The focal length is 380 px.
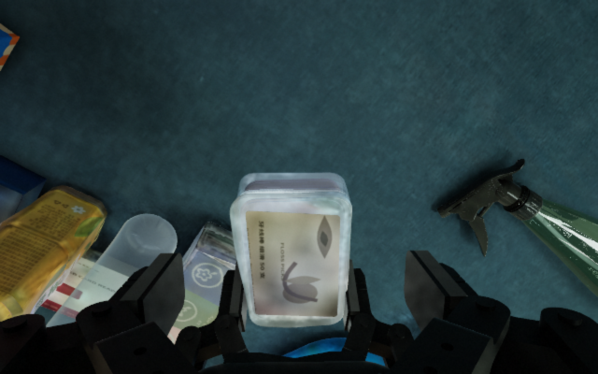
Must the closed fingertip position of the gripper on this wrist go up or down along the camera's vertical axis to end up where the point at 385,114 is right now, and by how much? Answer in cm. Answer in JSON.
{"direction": "up", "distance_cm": 9.8}

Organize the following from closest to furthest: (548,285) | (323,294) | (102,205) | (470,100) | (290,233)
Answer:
1. (290,233)
2. (323,294)
3. (470,100)
4. (102,205)
5. (548,285)

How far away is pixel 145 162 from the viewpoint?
14.17 inches

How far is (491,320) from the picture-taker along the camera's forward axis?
0.094m

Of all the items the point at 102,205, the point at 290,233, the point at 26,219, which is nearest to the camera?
the point at 290,233

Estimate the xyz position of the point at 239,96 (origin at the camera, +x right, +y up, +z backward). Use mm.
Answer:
(-53, 80, -334)

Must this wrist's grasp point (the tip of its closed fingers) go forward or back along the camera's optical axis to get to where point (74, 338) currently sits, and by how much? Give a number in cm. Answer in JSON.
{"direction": "back", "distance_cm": 5.6}

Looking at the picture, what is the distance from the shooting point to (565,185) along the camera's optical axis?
37.9 centimetres

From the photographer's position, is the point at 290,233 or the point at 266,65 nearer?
the point at 290,233

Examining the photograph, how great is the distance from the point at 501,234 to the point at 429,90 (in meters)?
0.182

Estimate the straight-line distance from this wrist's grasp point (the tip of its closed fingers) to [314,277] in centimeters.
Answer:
6.3

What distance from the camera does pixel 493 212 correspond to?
0.391 m

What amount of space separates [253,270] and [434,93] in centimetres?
23.4

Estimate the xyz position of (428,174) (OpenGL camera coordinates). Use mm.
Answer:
(127, 12, -371)

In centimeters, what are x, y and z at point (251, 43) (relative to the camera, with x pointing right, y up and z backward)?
(-4.0, 12.0, -31.5)

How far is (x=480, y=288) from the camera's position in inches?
17.11

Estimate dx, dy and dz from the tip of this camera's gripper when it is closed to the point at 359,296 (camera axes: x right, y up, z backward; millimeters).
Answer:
(37, -31, -67)

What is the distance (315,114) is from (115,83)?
0.580 ft

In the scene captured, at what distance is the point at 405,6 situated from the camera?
30.5 cm

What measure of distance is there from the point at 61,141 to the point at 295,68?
0.746 feet

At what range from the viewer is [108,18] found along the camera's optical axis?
1.001ft

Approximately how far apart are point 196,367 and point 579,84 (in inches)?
15.04

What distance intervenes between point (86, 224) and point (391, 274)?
315 millimetres

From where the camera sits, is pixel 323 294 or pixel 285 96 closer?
pixel 323 294

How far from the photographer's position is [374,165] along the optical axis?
365 mm

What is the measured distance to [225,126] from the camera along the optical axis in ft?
1.135

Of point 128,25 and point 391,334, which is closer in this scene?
point 391,334
